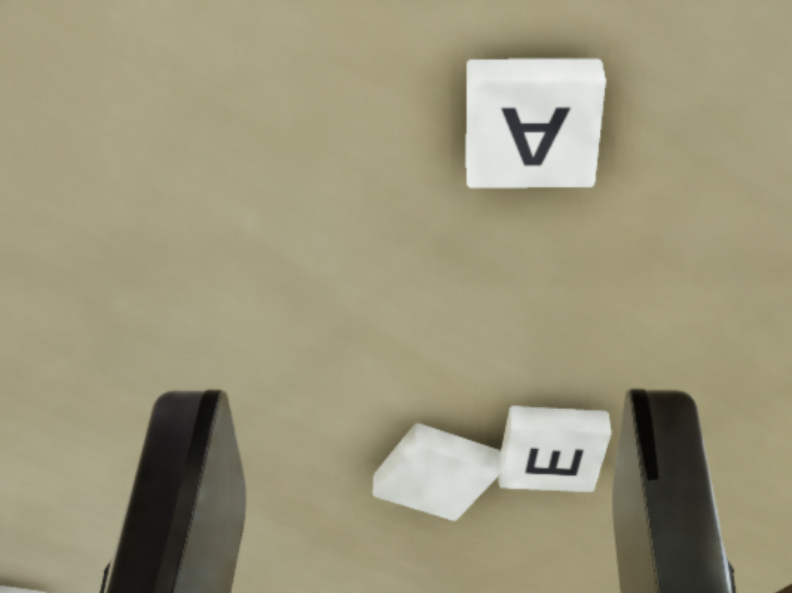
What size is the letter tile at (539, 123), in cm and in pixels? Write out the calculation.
Physical size ≈ 1.9 cm
Opposite edges: (466, 123), (601, 123)
Apparent size = 601 - 466 = 135 px
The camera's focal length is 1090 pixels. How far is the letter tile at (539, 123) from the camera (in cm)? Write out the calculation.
Distance = focal length · physical size / apparent size = 1090 · 1.9 / 135 = 15.3 cm
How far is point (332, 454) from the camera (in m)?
0.212
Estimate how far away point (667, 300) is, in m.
0.184
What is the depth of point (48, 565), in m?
0.238
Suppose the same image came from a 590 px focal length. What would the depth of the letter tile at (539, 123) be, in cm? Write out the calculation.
Distance = focal length · physical size / apparent size = 590 · 1.9 / 135 = 8.3 cm
